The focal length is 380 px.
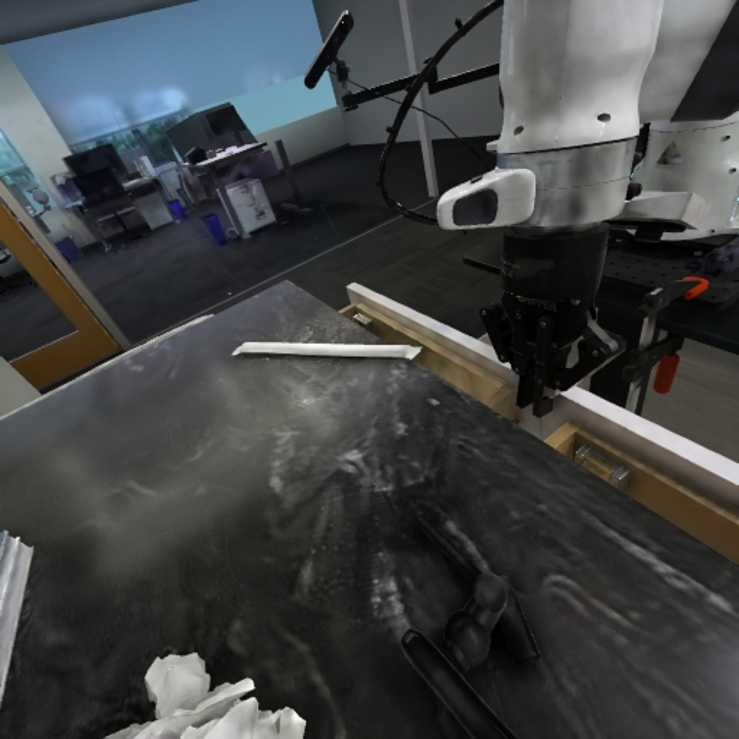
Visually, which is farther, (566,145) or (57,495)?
(57,495)

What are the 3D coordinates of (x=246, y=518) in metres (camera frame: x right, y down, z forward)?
(-0.091, 0.111, 0.281)

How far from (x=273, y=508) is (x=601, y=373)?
690 millimetres

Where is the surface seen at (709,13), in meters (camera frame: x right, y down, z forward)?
(0.207, -0.217, 0.231)

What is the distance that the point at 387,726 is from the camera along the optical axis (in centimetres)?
17.2

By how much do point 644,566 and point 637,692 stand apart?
5.6cm

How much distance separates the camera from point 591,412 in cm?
33.8

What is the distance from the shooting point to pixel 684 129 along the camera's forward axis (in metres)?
0.50

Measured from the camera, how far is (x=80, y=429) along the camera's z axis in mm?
439

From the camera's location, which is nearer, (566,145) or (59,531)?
(566,145)

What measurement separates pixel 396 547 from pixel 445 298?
2.06m

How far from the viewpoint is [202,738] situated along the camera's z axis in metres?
0.15

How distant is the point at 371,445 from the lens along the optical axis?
12.00 inches

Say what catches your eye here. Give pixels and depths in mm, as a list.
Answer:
- white wrapped stick [328, 348]: 413 mm

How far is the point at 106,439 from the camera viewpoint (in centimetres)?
40.9

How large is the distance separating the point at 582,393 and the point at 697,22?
0.871 ft

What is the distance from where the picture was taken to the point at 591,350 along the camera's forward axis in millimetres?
287

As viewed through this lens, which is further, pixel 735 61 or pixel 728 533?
pixel 728 533
